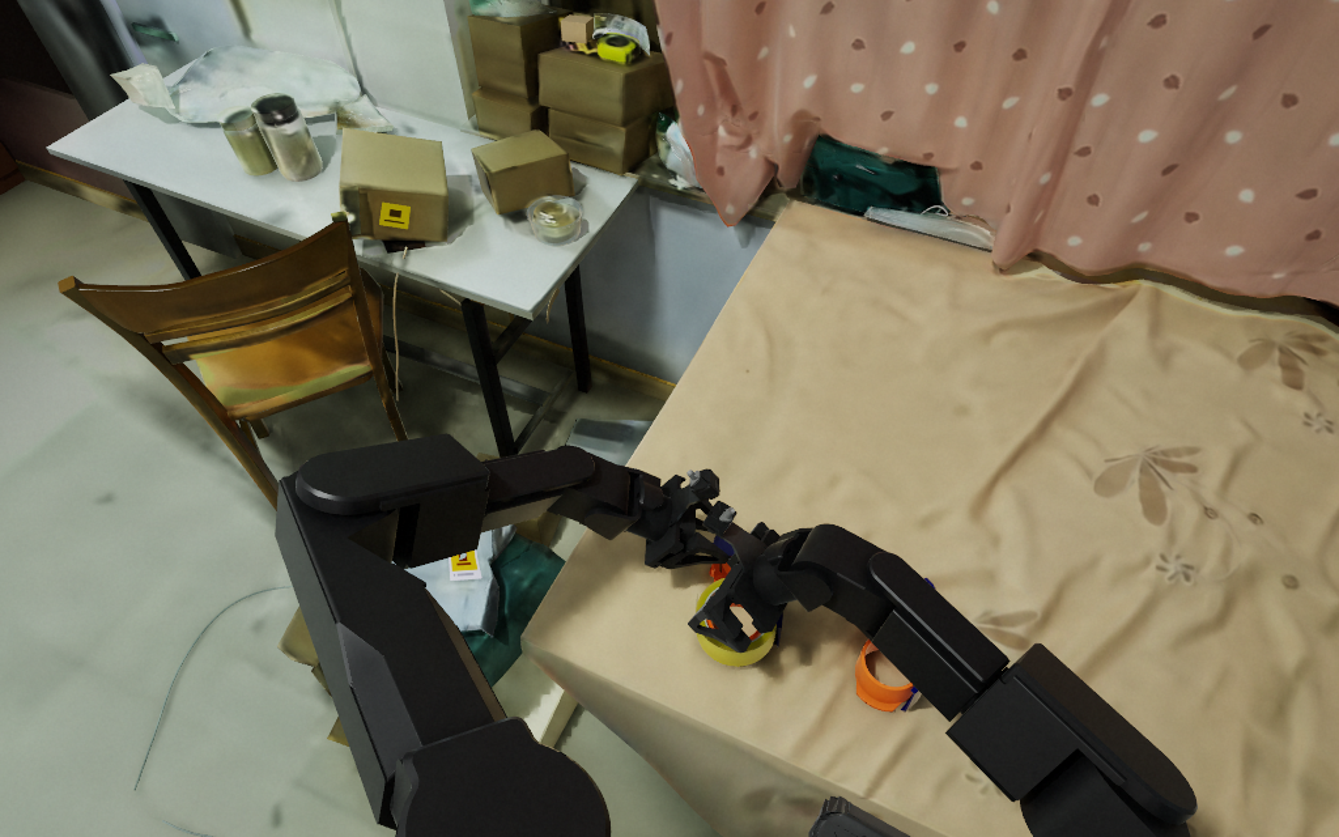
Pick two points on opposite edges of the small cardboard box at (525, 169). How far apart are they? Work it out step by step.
Real span ≈ 18.4 cm
Edge pixels: (480, 181), (570, 159)
Span in the image = √((570 - 480)² + (181 - 159)²) = 93 px
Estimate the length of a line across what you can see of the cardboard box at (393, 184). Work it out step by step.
Real span ≈ 18.7 cm
Edge pixels: (338, 183), (447, 186)
Span in the image = √((447 - 338)² + (186 - 183)²) = 109 px
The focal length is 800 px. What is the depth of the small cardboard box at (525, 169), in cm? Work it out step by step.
Depth = focal length × real span / span in the image = 800 × 18.4 / 93 = 158.3 cm
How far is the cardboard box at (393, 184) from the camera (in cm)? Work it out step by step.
Depth = focal length × real span / span in the image = 800 × 18.7 / 109 = 137.2 cm
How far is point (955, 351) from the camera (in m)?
1.28
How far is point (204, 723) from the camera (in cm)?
166.8
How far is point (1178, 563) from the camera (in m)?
1.03
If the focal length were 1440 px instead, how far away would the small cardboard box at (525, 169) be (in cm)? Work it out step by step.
Depth = focal length × real span / span in the image = 1440 × 18.4 / 93 = 284.9 cm
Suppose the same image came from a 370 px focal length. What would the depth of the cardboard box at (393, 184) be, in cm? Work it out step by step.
Depth = focal length × real span / span in the image = 370 × 18.7 / 109 = 63.5 cm
